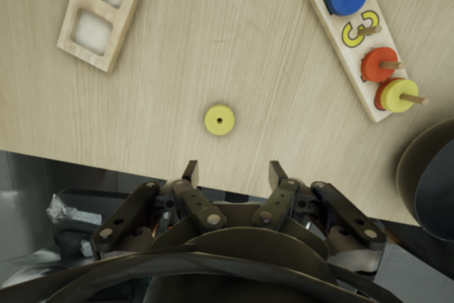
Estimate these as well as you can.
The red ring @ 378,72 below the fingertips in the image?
No.
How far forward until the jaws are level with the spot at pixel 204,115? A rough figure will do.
I'd say 4 in.
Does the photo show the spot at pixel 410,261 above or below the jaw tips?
The spot at pixel 410,261 appears below the jaw tips in the photo.
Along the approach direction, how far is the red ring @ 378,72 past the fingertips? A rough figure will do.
The red ring @ 378,72: 3 in.
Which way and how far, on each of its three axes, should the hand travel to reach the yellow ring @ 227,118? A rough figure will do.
0 in to the left, 1 in up and 3 in forward in the hand's frame.
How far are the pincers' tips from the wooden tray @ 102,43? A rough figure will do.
Around 8 in to the wooden tray @ 102,43.
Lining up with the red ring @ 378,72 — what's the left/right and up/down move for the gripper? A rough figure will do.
Adjust 6 in to the right and 3 in up.
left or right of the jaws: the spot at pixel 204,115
It's left for the spot at pixel 204,115.
